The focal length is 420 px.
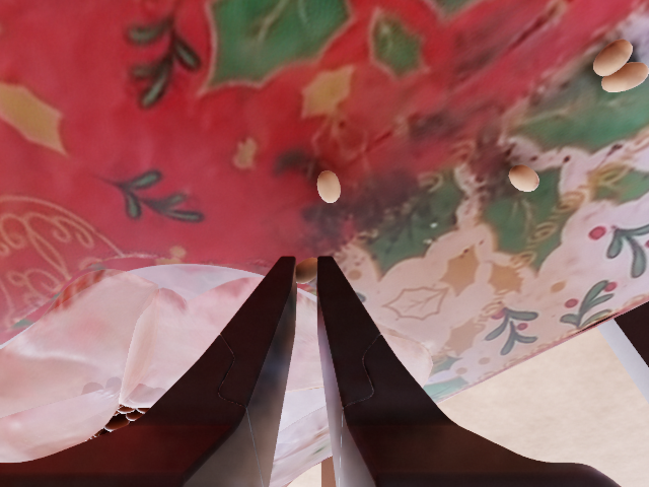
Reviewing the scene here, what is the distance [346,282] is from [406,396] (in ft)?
0.116

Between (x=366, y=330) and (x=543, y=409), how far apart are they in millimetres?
1907

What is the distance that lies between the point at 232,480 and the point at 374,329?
0.037 metres

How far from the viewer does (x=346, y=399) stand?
0.068 m

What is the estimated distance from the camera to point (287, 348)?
0.100 metres

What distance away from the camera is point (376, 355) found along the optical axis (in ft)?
0.253

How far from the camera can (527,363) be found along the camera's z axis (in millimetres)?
1464

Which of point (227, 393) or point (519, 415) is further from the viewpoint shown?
point (519, 415)

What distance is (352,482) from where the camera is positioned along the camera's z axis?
0.063 m

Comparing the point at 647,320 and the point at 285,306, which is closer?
the point at 285,306

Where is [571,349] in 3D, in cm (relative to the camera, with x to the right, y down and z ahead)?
(83.8, 35.9, 141.8)

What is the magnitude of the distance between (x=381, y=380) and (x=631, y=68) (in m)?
0.088

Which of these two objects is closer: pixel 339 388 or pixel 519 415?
pixel 339 388

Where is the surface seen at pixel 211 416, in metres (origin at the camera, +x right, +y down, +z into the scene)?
(-0.018, 0.027, 0.065)

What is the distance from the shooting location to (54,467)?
47mm

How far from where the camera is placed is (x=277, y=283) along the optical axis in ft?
0.324

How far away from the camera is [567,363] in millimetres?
1469
